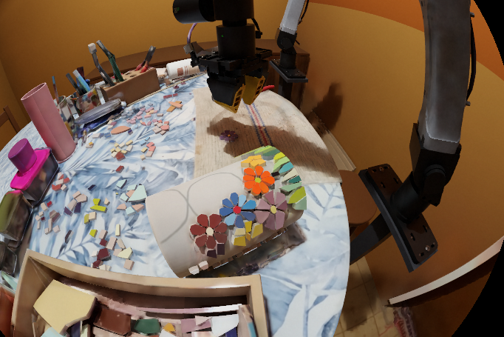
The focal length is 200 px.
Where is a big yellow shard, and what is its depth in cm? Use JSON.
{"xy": [61, 298], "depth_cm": 13.1}
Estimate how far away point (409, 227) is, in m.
0.21
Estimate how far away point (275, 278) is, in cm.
21.3
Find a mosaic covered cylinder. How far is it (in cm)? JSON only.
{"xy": [219, 232], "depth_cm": 17.3}
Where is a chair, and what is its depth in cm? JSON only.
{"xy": [5, 115], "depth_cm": 64.5}
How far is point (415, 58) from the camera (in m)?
0.45
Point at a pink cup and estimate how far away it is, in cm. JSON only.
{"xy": [50, 129], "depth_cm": 32.7}
